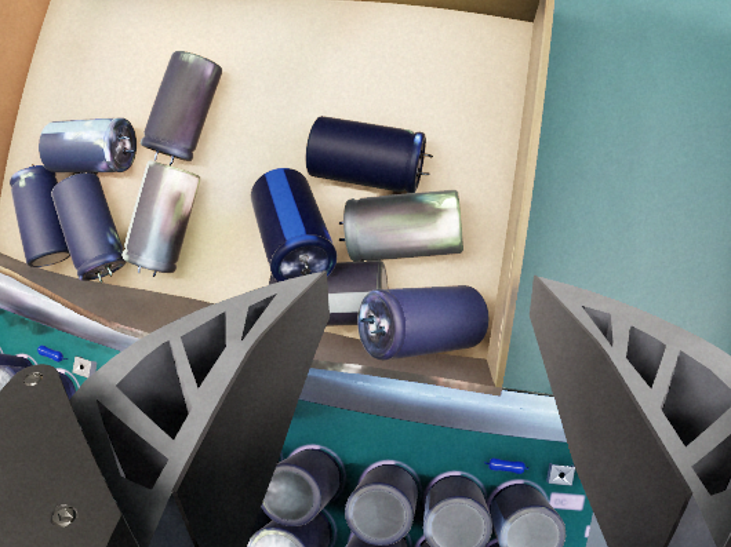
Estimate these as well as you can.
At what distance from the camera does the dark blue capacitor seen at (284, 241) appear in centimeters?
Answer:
28.1
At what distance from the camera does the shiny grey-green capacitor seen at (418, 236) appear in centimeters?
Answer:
29.7
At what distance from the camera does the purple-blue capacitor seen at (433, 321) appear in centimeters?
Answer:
27.8
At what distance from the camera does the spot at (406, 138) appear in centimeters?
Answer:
29.9
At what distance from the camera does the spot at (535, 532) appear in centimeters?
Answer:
26.7
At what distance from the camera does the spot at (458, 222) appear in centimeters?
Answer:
29.2
